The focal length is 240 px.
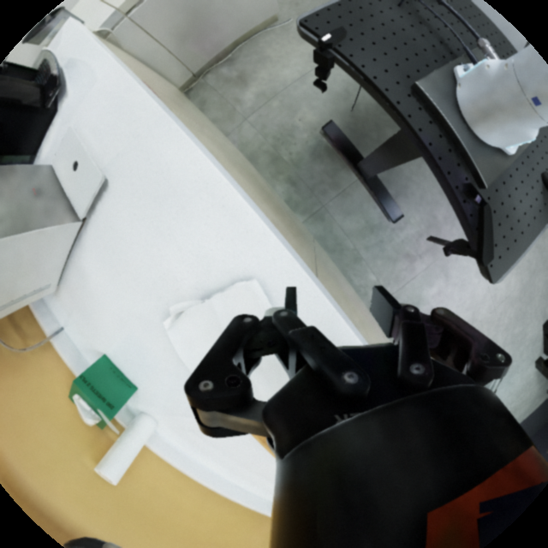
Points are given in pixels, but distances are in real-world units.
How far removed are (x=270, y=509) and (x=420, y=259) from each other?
1316 mm

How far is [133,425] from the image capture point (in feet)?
1.405

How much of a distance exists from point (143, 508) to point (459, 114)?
106.8cm

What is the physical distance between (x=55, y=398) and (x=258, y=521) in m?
0.738

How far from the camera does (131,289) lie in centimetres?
36.8

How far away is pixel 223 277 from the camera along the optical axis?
0.333 meters

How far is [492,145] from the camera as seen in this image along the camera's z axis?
243mm

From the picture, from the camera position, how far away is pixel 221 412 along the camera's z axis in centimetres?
7.1

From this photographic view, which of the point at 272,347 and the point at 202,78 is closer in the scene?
the point at 272,347

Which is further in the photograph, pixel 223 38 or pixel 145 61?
pixel 223 38

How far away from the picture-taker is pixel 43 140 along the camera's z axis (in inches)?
12.26

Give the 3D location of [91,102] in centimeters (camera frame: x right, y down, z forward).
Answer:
(-35.5, -33.3, 27.6)

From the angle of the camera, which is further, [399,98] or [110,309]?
[110,309]

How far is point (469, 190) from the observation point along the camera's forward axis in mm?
289

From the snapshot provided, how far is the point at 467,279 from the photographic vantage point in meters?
1.056

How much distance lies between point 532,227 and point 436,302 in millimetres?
952

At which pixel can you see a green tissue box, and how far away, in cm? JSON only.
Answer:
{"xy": [90, 386], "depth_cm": 35.5}

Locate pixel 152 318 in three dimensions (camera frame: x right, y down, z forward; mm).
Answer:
(-213, 78, 377)

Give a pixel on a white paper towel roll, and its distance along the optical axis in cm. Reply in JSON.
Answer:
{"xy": [116, 461], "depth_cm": 32.3}
